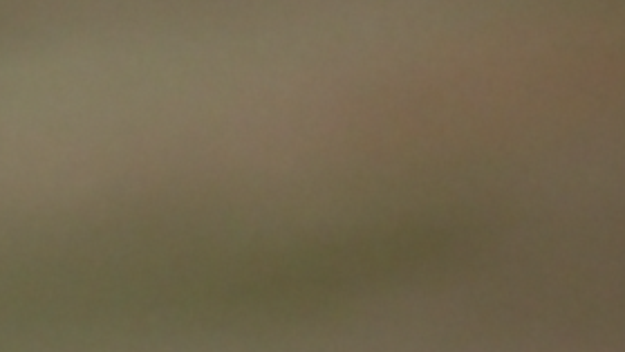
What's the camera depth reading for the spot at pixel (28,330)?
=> 99.0 cm
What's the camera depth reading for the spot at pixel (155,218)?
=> 94.4 cm
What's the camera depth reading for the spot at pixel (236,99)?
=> 89.4 cm
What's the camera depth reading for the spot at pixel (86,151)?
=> 90.1 cm
